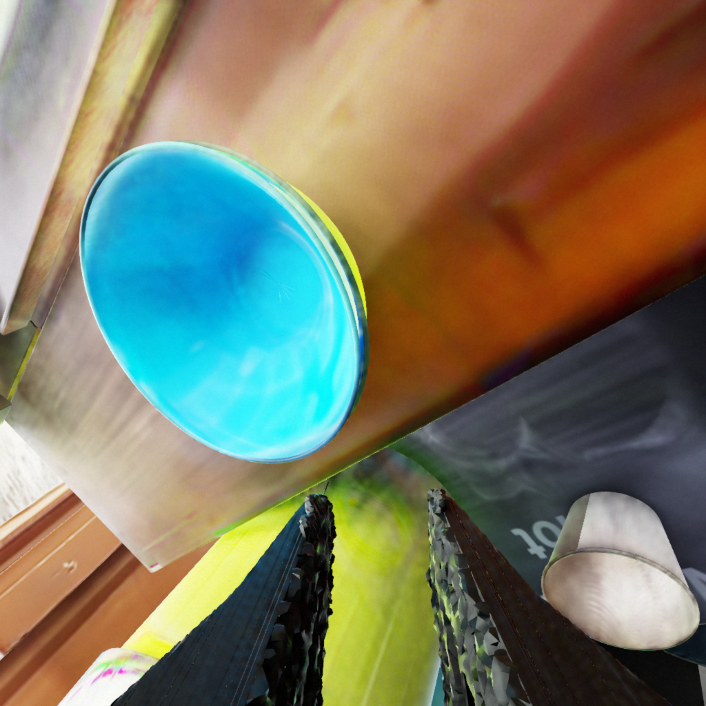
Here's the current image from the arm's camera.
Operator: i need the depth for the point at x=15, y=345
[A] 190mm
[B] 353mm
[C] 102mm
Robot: B
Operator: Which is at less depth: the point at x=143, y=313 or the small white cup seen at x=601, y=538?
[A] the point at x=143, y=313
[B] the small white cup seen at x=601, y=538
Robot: A
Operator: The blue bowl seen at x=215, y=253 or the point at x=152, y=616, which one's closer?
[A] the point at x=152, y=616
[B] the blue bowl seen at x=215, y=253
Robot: B
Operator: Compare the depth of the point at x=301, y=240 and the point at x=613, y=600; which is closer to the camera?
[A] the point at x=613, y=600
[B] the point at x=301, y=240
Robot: B
